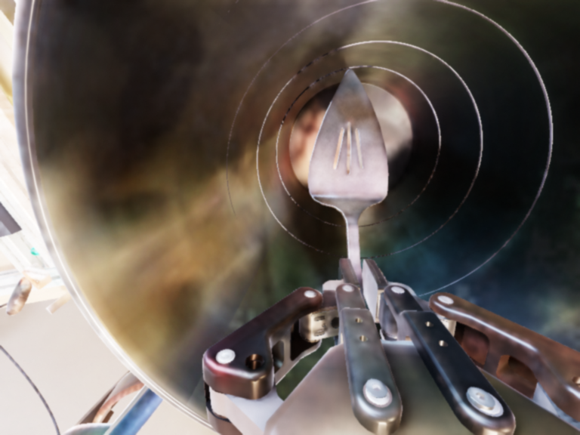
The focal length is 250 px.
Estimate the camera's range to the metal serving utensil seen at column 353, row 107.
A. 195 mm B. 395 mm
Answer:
A. 195 mm
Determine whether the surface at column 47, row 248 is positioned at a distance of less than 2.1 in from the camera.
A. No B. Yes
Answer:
A. No
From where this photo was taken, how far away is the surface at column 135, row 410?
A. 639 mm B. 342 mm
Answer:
B. 342 mm
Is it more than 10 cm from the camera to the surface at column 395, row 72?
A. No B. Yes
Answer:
B. Yes
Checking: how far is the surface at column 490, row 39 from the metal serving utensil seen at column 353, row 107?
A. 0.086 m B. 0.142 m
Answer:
A. 0.086 m
